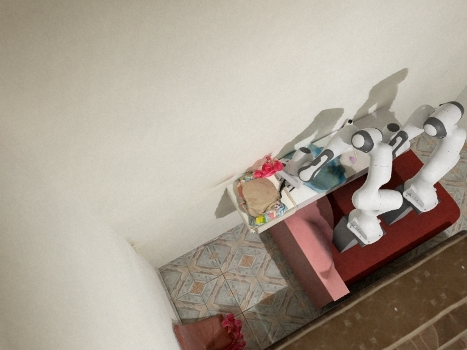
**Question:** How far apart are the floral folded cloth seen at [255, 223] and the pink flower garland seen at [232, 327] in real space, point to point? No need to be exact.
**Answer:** about 1.1 meters

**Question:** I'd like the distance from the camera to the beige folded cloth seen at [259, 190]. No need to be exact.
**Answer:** about 2.4 meters

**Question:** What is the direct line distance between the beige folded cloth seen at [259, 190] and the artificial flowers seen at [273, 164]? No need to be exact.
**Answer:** about 0.2 meters

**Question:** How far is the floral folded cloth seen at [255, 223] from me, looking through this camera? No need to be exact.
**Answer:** about 2.3 meters

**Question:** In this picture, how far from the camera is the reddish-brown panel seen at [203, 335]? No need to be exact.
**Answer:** about 2.8 meters

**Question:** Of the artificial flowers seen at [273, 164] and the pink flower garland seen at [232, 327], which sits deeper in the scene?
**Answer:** the pink flower garland

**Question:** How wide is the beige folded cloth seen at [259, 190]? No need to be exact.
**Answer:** about 0.2 meters

